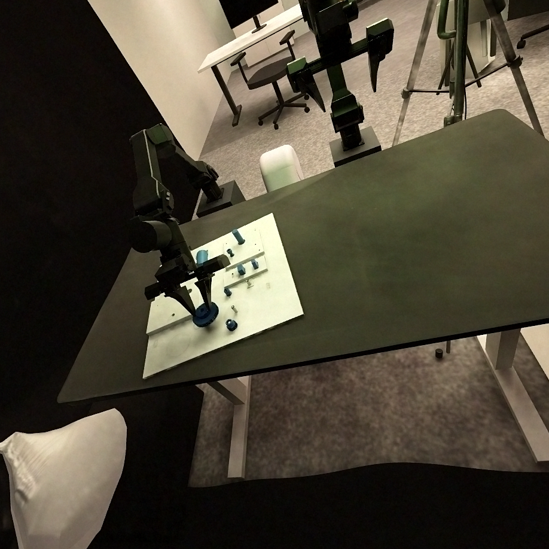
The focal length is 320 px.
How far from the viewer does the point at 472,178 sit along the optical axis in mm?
695

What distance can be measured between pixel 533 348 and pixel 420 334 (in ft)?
3.037

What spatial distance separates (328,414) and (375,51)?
120.3 cm

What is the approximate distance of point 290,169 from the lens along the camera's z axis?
1096 mm

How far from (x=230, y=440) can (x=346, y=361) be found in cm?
61.0

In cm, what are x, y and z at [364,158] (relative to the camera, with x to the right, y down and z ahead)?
(25.7, -33.2, 91.1)

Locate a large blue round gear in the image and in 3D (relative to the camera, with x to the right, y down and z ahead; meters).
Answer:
(209,318), at (-0.141, 0.094, 0.672)

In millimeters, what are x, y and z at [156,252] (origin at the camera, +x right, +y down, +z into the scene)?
(-398, -76, 1045)

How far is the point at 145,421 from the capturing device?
126.5 centimetres

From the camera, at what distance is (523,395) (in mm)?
1057

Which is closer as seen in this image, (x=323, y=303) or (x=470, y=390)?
(x=323, y=303)

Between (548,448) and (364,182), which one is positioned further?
(548,448)

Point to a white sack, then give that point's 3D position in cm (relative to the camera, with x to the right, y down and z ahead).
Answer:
(51,469), at (-73.7, 64.1, 102.0)

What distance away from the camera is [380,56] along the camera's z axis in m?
0.567

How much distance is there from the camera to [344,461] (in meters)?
1.155

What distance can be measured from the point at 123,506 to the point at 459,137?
60.02 inches

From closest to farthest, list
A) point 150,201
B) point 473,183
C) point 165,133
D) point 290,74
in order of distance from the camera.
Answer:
point 290,74 → point 150,201 → point 473,183 → point 165,133

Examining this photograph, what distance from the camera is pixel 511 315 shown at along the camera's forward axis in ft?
1.589

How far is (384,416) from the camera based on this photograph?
1.200m
